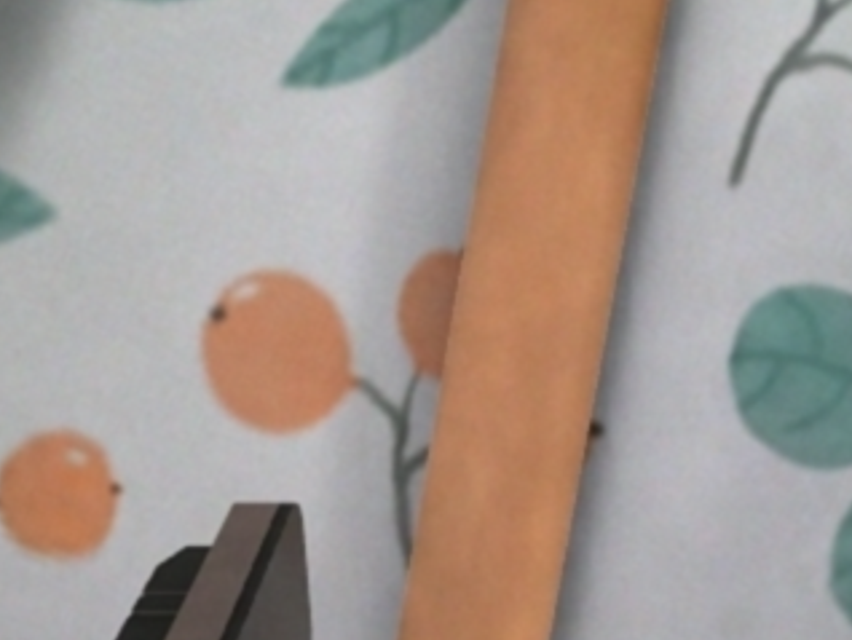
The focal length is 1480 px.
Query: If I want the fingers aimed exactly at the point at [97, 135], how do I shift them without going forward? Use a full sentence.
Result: To point right at the point at [97, 135], I need to shift 8.8 cm to the left and 2.6 cm up.
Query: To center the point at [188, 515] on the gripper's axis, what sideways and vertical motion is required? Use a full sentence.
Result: To line the gripper up with the point at [188, 515] in its own frame, it should move 7.4 cm to the left and 4.1 cm down.
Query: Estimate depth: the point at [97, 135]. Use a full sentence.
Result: The point at [97, 135] sits 26.9 cm from the camera.
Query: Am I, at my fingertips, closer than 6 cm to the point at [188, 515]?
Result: No
